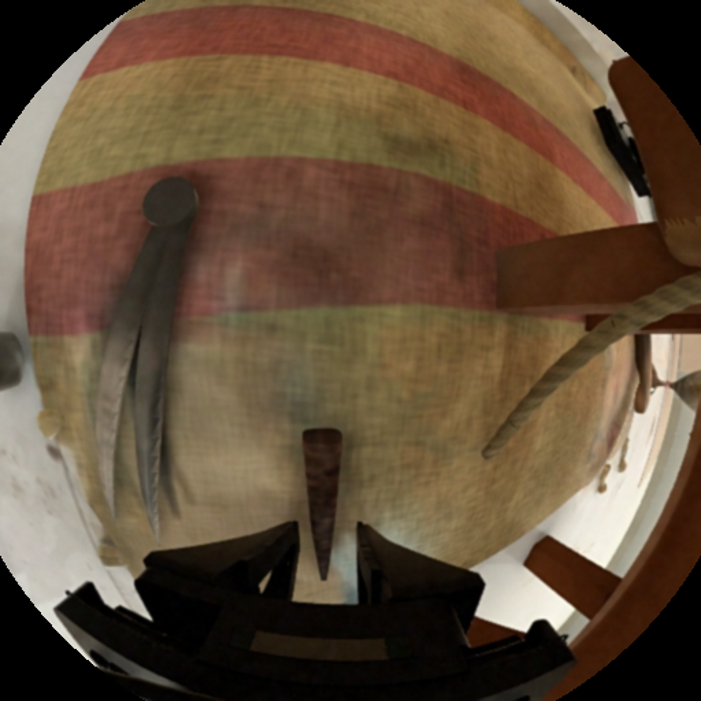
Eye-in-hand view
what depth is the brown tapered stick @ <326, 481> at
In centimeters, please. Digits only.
10.5
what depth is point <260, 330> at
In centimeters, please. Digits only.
10.3
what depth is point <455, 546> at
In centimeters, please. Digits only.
16.0
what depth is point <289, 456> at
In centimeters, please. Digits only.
11.2
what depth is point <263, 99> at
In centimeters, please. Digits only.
8.9
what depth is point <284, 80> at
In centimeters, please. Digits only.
9.0
